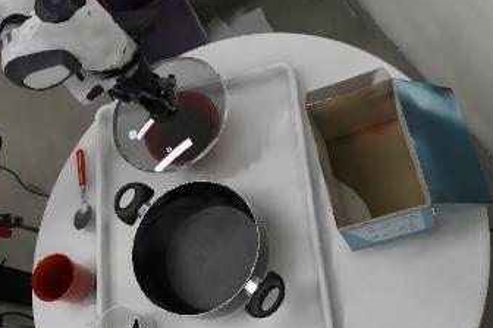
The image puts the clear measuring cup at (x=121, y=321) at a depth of 1.2 meters.
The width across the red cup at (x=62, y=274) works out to 0.1 meters.
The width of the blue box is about 0.3 meters.
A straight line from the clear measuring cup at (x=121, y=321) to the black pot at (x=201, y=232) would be 0.2 meters long.
